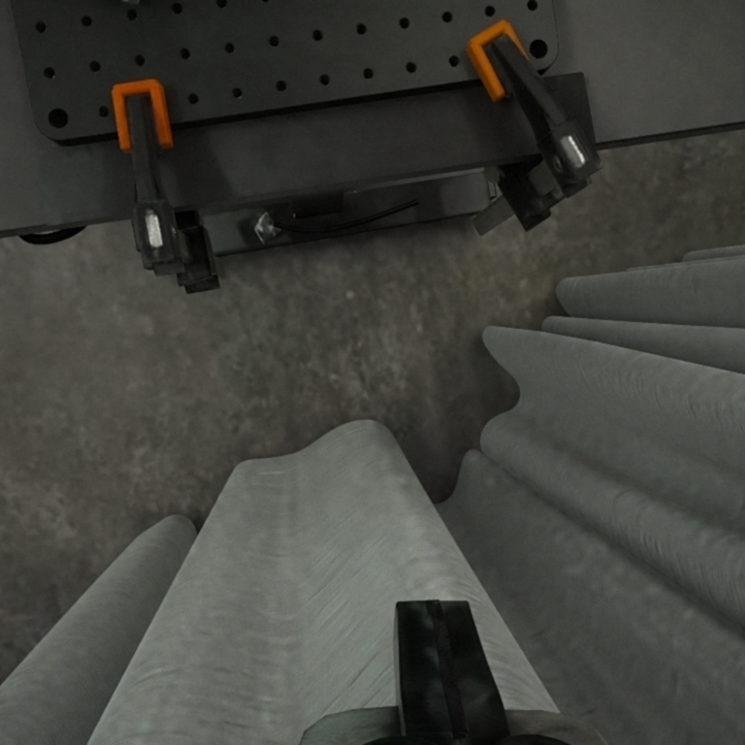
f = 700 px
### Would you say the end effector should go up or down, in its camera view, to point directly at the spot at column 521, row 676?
down

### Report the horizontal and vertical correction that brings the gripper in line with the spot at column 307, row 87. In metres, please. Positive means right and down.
-0.047, -0.177

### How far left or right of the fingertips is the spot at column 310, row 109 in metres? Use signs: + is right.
-0.046

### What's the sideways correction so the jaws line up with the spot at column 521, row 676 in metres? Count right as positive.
0.067

